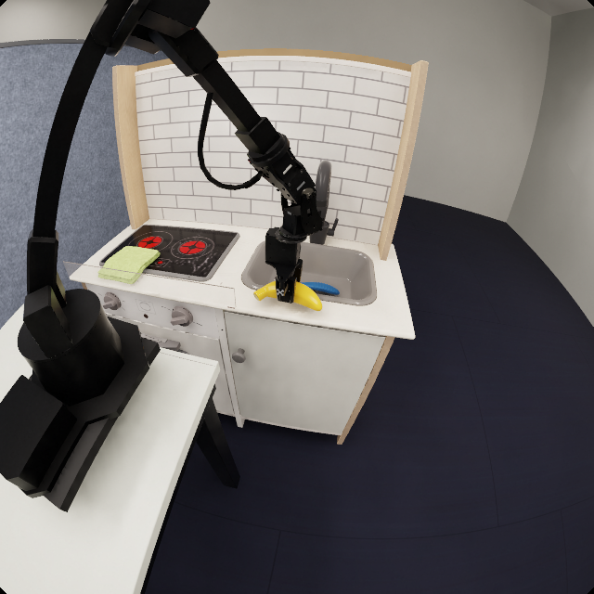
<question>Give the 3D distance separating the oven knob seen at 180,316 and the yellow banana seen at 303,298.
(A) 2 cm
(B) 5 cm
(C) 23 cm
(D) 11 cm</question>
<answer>(C)</answer>
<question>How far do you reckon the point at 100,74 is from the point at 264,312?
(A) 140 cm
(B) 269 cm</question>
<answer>(A)</answer>
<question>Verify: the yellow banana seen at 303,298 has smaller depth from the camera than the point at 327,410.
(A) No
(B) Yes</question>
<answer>(B)</answer>
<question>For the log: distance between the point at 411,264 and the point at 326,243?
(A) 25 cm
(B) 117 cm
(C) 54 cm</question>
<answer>(B)</answer>
